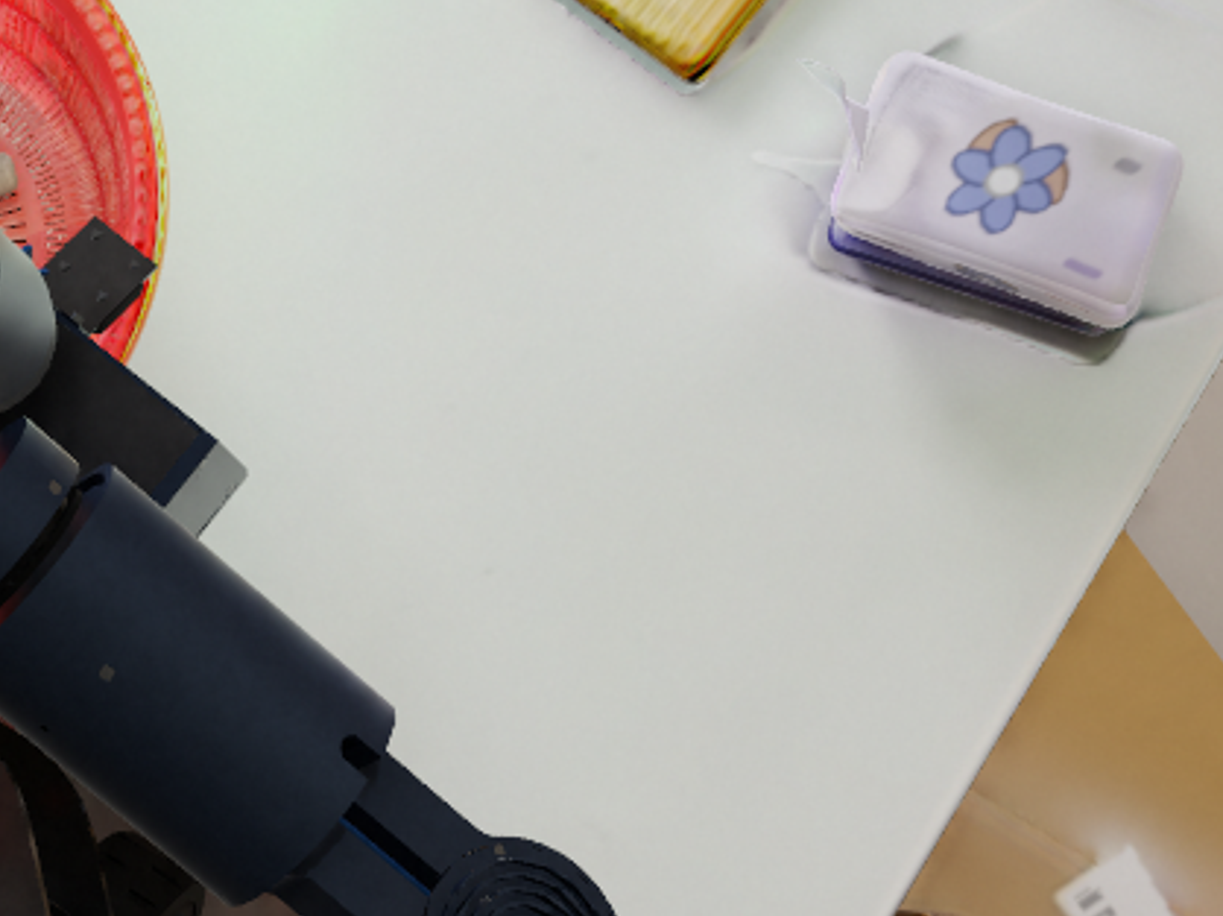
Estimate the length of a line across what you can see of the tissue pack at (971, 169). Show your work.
Physical span ≈ 7.7 cm
Endpoints: (934, 283), (1000, 85)
Span in pixels = √((1000 − 934)² + (283 − 85)²) = 209 px
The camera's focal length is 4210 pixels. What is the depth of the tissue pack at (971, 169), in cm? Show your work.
Distance from the camera = focal length × physical span / span in pixels = 4210 × 7.7 / 209 = 155.1 cm
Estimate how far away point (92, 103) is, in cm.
150.1
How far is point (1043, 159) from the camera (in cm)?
146.3
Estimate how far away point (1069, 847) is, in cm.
188.3
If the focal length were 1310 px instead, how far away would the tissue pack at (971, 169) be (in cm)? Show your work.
Distance from the camera = focal length × physical span / span in pixels = 1310 × 7.7 / 209 = 48.3 cm
